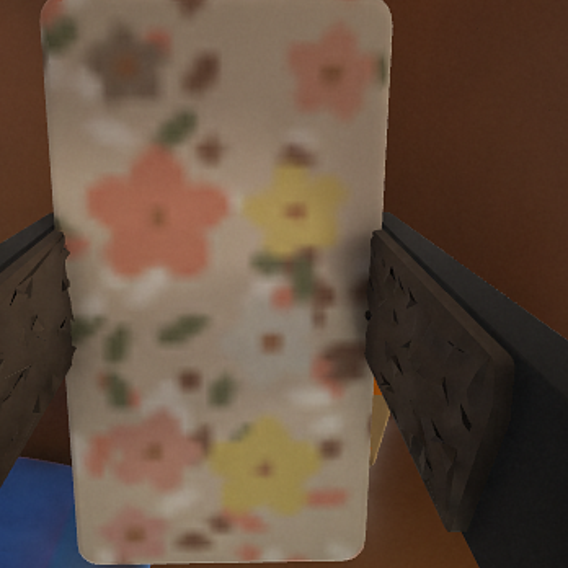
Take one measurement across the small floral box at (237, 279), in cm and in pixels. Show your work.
True size ≈ 5.5 cm
Edges: (67, 279), (368, 279)
Size in pixels = 368 - 67 = 301 px
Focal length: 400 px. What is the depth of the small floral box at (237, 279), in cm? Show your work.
Distance from the camera = focal length · true size / size in pixels = 400 · 5.5 / 301 = 7.3 cm
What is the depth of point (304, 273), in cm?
7.4
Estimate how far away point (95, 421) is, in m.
0.078
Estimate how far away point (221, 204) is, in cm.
7.2
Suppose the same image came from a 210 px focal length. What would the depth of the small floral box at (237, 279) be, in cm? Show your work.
Distance from the camera = focal length · true size / size in pixels = 210 · 5.5 / 301 = 3.8 cm
